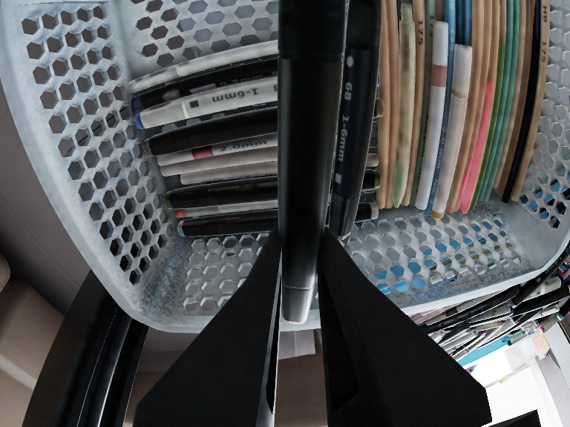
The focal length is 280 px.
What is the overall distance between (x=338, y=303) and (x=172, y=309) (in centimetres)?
15.5

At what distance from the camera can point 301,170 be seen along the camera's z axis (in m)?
0.070

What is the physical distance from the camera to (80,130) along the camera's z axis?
559 mm

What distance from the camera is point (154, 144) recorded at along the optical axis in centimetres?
16.3

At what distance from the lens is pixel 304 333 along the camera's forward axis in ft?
3.563

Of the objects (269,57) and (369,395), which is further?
(269,57)

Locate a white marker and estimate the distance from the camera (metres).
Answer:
[247,89], 0.146 metres

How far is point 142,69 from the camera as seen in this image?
146 mm

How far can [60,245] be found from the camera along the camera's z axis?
789mm

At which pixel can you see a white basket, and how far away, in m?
(169, 299), 0.185 m

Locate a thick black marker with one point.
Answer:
(349, 156)

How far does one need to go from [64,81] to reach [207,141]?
9.4cm

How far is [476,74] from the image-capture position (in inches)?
5.33

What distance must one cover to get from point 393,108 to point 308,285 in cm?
12.4

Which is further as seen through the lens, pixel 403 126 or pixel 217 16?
pixel 403 126

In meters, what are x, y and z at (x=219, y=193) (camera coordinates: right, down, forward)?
(-0.044, -0.014, 0.186)

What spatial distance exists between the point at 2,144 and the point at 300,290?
1030mm

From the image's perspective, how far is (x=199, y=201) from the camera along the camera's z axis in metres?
0.189

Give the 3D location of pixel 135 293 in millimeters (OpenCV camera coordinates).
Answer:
(-101, 55, 166)

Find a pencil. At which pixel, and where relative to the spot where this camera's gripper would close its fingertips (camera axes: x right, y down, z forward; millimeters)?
(516, 189), offset (188, -29, 75)
